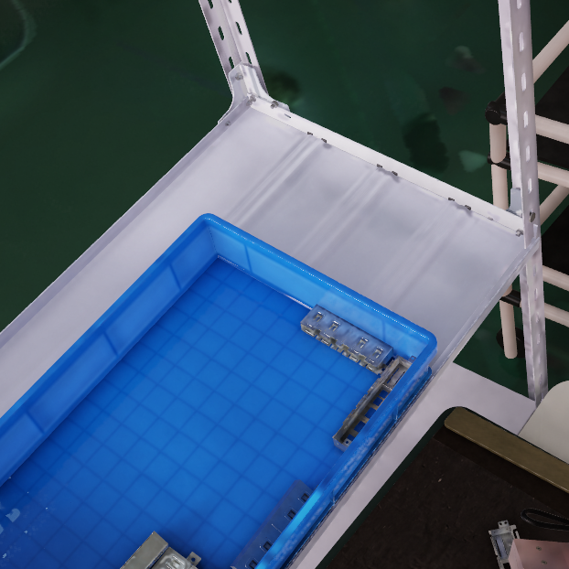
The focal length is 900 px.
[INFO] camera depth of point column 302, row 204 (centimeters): 122.7
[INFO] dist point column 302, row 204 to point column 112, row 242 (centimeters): 26.3
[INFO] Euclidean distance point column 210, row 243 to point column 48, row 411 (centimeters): 29.2
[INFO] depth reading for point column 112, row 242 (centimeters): 123.2
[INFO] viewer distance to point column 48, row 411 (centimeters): 105.0
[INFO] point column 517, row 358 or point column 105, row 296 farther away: point column 517, row 358
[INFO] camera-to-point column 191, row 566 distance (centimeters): 94.6
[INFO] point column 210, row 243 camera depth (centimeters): 116.7
